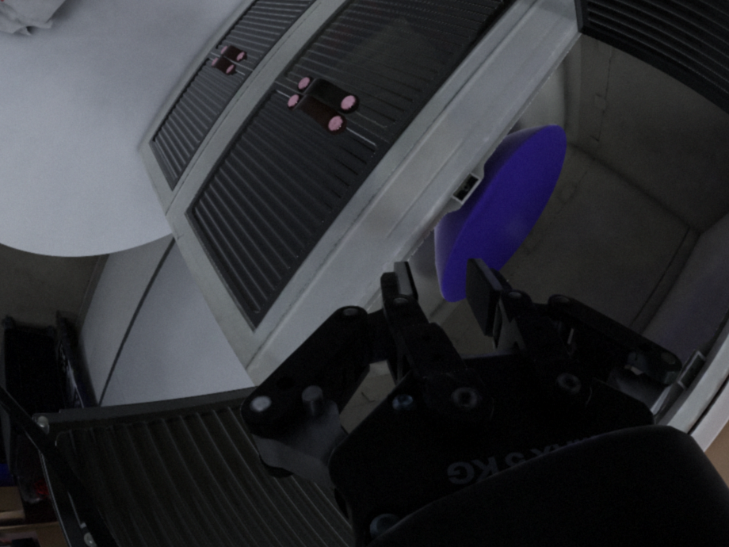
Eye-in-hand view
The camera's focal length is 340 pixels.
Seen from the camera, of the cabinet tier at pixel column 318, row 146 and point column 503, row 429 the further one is the cabinet tier at pixel column 318, row 146.
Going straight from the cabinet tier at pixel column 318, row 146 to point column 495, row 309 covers 9 inches.
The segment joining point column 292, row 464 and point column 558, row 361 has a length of 3 inches.
